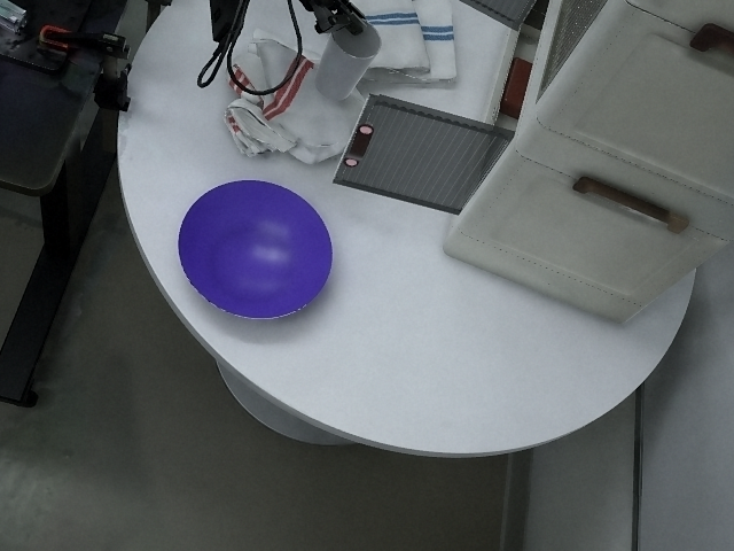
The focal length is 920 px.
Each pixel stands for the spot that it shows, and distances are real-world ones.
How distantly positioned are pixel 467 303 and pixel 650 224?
0.287 meters

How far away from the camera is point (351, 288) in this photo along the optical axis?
126.5 cm

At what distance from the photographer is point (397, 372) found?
1.229 m

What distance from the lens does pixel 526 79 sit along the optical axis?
4.776 ft

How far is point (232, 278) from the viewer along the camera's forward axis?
1221 mm

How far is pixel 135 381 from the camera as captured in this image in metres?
1.888

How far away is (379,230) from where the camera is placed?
1.316 metres

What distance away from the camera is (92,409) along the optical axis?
184.2 cm

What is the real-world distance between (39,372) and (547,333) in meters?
1.059

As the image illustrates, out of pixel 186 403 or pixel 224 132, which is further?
pixel 186 403

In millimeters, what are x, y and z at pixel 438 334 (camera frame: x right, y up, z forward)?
(99, -82, 1269)

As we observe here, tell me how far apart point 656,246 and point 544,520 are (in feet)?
2.635

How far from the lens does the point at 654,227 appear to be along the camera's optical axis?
1.142 m

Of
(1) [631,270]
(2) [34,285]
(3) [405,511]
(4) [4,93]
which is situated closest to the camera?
(4) [4,93]

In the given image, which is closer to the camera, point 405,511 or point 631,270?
point 631,270

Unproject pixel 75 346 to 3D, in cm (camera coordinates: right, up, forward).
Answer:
(-59.4, -14.4, 188.7)

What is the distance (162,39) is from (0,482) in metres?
0.914
